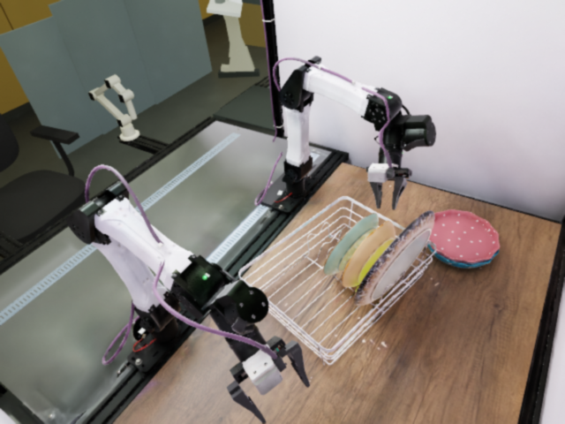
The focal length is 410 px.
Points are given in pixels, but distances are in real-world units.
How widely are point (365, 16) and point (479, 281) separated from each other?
814 millimetres

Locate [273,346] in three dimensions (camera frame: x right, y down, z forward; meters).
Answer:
(-0.016, 0.229, 0.694)

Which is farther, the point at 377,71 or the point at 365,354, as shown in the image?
the point at 377,71

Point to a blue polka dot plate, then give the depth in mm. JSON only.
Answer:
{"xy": [455, 264], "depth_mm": 1080}

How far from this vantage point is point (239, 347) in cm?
69.1

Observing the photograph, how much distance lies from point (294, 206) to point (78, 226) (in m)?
0.702

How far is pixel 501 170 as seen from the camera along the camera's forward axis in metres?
1.258

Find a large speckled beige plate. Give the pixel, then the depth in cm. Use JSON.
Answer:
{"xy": [412, 235], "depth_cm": 83.6}

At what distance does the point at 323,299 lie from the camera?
41.38 inches

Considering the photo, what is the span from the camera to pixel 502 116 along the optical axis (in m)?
1.160

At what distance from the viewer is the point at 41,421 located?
2.868 feet

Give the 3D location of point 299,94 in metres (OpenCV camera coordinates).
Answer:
(0.044, -0.302, 1.047)

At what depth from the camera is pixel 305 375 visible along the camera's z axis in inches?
27.99

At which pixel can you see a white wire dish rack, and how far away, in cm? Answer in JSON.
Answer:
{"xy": [315, 344], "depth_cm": 86.8}

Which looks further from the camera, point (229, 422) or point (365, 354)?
point (365, 354)

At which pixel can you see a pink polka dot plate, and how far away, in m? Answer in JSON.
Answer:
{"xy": [481, 240], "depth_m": 1.128}

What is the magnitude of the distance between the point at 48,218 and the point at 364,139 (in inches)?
56.38

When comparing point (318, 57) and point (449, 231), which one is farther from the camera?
point (449, 231)

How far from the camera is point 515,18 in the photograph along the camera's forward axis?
3.307 feet

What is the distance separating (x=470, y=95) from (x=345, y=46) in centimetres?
40.9

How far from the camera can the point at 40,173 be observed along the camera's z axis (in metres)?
2.129
